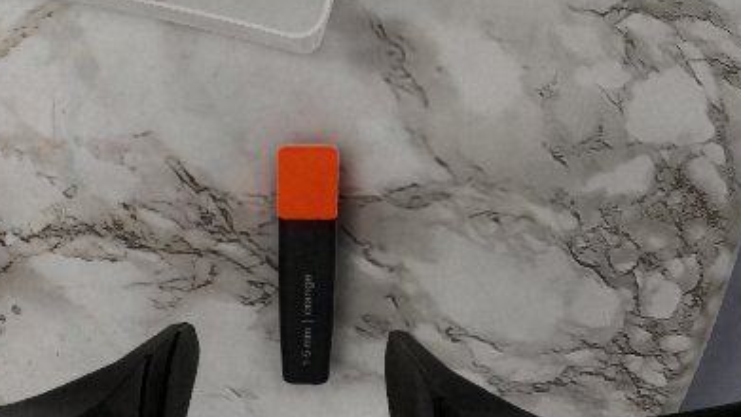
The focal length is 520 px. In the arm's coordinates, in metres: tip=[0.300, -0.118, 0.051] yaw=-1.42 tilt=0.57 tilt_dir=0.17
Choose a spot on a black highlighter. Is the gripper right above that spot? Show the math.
Black highlighter: pixel (307, 353)
Where the gripper would land: (301, 251)
Gap right in the picture ≈ 0.003 m
Gap up in the picture ≈ -0.046 m
Picture right, in the arm's axes = (cos(yaw), sin(yaw)) = (cos(-1.42), sin(-1.42)) = (0.150, -0.989)
Picture up, in the arm's axes = (-sin(yaw), cos(yaw)) = (0.989, 0.150)
Move = gap right · picture right + gap up · picture up = 0.003 · (0.150, -0.989) + (-0.046) · (0.989, 0.150) = (-0.045, -0.010) m
Goal = tip + move = (0.300, -0.118) + (-0.045, -0.010) = (0.255, -0.128) m
Length of the move = √((-0.045)² + (-0.010)²) = 0.046 m
Lined up (within 0.02 m)? 0.046 ≥ 0.02, so no
